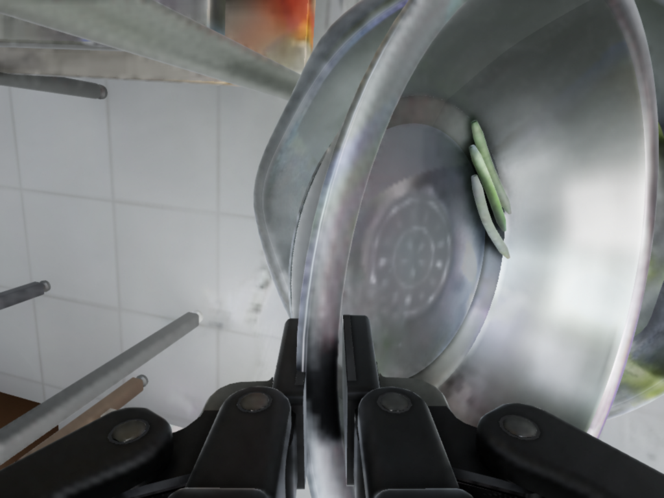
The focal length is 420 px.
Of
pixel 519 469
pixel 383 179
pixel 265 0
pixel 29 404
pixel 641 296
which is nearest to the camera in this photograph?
pixel 519 469

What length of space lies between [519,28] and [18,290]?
1.330 m

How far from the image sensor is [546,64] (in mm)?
188

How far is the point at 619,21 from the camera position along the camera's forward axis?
165mm

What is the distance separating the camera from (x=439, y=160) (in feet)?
0.701

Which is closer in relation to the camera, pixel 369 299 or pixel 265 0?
pixel 369 299

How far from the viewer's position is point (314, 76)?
331mm

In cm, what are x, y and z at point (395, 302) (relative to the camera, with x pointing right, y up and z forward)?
(3.2, -2.6, 20.8)

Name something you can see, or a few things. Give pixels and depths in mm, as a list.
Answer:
- green bean (487, 218): 237 mm

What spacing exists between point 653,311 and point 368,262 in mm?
306

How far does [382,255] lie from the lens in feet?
0.646

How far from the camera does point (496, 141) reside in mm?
227

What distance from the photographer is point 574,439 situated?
0.061m

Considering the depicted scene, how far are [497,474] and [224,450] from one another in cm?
4.0

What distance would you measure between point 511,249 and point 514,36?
12.6cm

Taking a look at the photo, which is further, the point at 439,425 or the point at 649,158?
the point at 649,158

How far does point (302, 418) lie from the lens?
3.09 inches

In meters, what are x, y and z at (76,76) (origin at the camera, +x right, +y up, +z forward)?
(-0.445, 0.300, 0.731)
